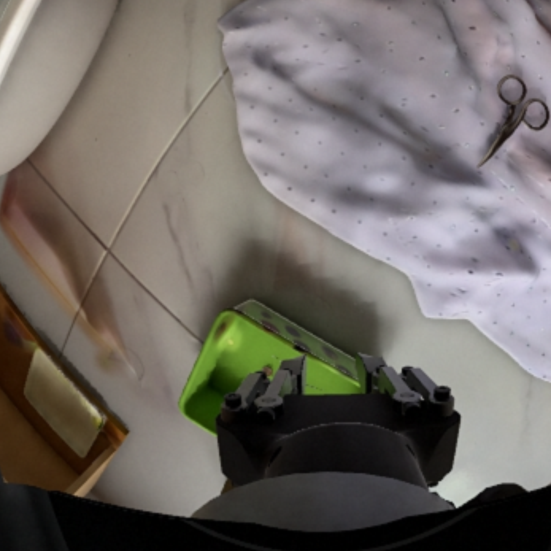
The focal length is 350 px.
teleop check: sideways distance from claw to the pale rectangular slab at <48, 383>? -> For the pale rectangular slab: 37.7 cm to the left.
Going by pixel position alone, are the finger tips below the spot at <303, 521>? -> Nope.
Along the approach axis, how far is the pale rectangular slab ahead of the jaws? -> Roughly 12.1 cm ahead of the tips.
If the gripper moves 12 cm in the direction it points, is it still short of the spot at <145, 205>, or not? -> Nope
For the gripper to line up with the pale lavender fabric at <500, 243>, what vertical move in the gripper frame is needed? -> Jog 8.1 cm up.
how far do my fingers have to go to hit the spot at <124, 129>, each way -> Roughly 20.2 cm to the left, 20.0 cm up and 7.3 cm forward.
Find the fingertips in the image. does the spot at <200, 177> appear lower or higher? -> The spot at <200, 177> is higher in the image.
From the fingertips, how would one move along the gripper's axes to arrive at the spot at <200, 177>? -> The spot at <200, 177> is 11.4 cm to the left, 14.1 cm up and 6.9 cm forward.
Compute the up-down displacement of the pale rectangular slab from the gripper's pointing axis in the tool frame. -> Roughly 9.6 cm down.
